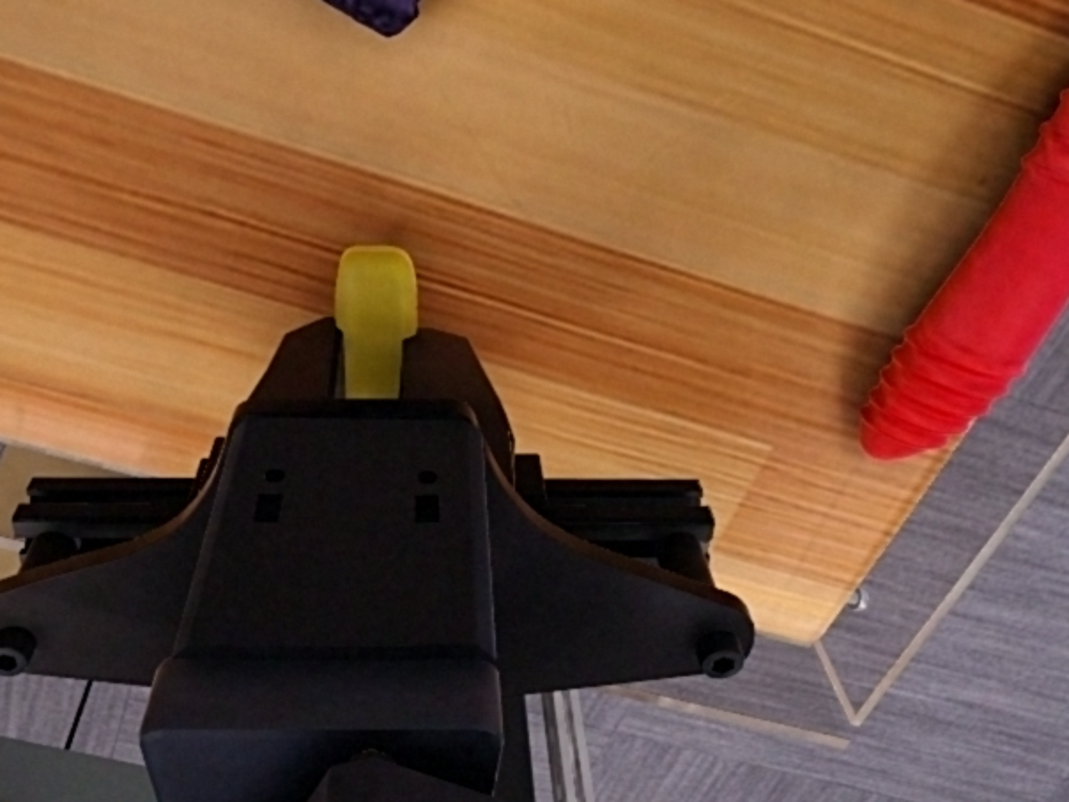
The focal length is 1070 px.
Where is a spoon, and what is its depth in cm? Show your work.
Pixel: (986, 296)
Edges: (977, 238), (1068, 299)
Apparent size = √((1068 − 977)² + (299 − 238)²) = 110 px
Actual size ≈ 2.0 cm
Distance from the camera = focal length × actual size ÷ apparent size = 1070 × 2.0 ÷ 110 = 19.5 cm
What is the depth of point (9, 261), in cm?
20.1
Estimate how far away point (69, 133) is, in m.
0.189
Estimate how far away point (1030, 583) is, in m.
1.035
